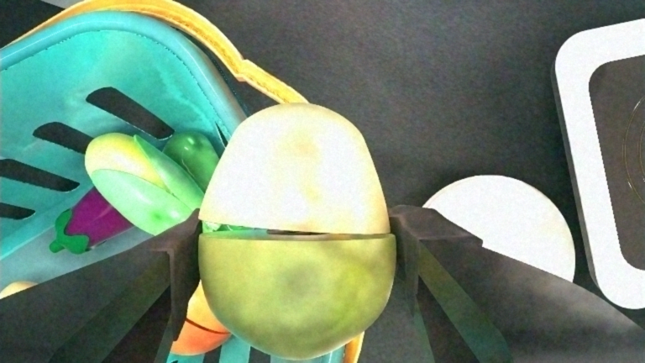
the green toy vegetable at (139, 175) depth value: 26.1 cm
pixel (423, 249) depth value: 11.2 cm
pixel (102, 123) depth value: 26.7 cm
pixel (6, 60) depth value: 19.8 cm
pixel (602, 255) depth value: 28.0 cm
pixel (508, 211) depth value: 30.9 cm
